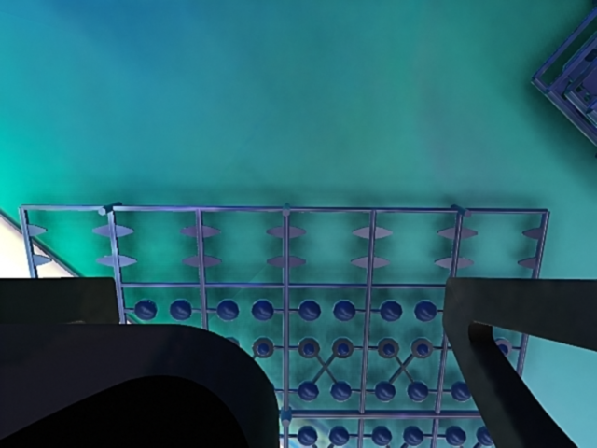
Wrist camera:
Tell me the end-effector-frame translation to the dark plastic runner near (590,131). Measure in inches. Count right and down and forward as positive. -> 3.7, -1.8, 0.9
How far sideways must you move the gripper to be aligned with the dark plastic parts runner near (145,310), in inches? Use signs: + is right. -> -2.0
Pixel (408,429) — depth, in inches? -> 6.0
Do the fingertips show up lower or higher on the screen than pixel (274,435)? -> higher
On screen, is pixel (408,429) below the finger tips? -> yes
